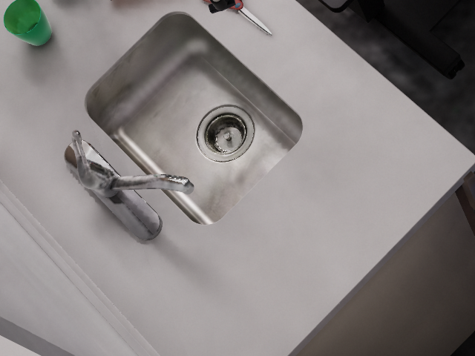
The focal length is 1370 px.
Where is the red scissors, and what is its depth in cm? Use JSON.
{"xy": [265, 29], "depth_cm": 248.9}
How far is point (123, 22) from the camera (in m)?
2.586
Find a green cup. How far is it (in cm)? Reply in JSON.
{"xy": [20, 21], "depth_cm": 261.5}
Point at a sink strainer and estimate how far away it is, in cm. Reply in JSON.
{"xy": [224, 134], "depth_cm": 263.7}
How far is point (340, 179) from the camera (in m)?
2.357
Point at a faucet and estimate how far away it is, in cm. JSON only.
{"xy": [185, 188], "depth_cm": 227.0}
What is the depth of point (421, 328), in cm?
278.1
